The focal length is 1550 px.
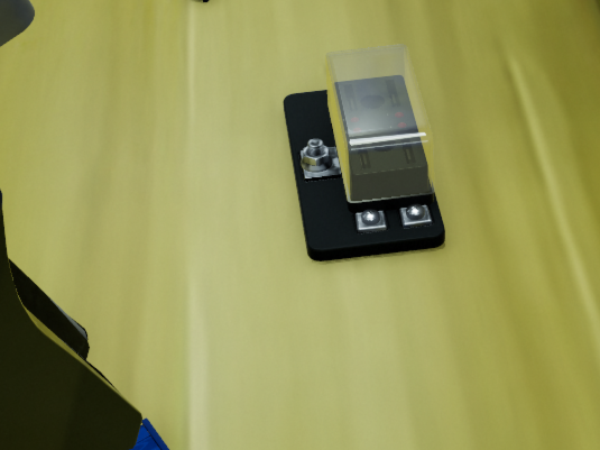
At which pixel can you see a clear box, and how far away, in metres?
(399,138), 0.555 metres

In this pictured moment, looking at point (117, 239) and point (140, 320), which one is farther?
point (117, 239)

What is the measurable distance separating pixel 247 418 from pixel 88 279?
0.094 metres

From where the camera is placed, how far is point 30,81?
66.6 cm

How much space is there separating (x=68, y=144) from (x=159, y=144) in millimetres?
37

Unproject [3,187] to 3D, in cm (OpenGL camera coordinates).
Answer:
(-11.6, 1.5, -60.9)

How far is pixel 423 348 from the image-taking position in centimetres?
52.3

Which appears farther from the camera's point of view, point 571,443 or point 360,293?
point 360,293

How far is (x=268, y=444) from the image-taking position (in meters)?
0.494

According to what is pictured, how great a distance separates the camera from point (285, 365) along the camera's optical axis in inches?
20.52

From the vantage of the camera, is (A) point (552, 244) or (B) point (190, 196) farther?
(B) point (190, 196)

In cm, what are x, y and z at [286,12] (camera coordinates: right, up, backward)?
(-0.6, 9.5, -69.5)

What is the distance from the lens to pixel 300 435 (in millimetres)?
496

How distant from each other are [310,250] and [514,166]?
93mm

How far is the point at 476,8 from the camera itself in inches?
27.07

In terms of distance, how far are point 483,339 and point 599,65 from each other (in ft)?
0.567

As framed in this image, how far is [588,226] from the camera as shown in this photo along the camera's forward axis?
56.7cm

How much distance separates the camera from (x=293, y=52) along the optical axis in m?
0.670
